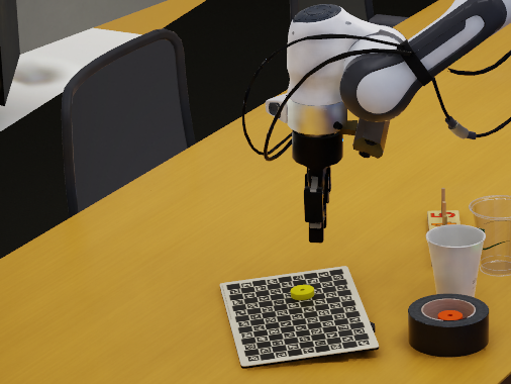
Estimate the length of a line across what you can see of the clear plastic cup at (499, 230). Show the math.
Actual size ≈ 13.0 cm
Edge pixels: (499, 195), (499, 276)
Apparent size = 276 - 195 = 81 px
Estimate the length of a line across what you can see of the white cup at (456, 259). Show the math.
Actual size ≈ 7.4 cm
Edge pixels: (430, 257), (479, 261)
Apparent size = √((479 - 430)² + (261 - 257)²) = 49 px
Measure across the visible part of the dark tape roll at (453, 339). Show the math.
Actual size ≈ 11.6 cm
Edge pixels: (407, 325), (488, 325)
Apparent size = 488 - 407 = 81 px
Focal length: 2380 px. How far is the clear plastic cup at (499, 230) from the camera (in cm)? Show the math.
Distance from the camera = focal length × actual size / apparent size = 2380 × 13.0 / 81 = 382.0 cm
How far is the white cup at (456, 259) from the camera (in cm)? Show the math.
Distance from the camera = focal length × actual size / apparent size = 2380 × 7.4 / 49 = 359.4 cm
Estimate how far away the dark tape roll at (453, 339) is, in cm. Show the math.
Distance from the camera = focal length × actual size / apparent size = 2380 × 11.6 / 81 = 340.8 cm
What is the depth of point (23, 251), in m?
3.805
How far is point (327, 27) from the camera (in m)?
3.376
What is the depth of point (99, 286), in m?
3.667
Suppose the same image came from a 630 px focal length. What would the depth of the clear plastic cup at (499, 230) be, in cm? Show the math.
Distance from the camera = focal length × actual size / apparent size = 630 × 13.0 / 81 = 101.1 cm
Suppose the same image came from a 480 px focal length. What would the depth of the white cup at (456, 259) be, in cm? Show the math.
Distance from the camera = focal length × actual size / apparent size = 480 × 7.4 / 49 = 72.5 cm
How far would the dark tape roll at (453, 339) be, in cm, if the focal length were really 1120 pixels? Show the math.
Distance from the camera = focal length × actual size / apparent size = 1120 × 11.6 / 81 = 160.4 cm
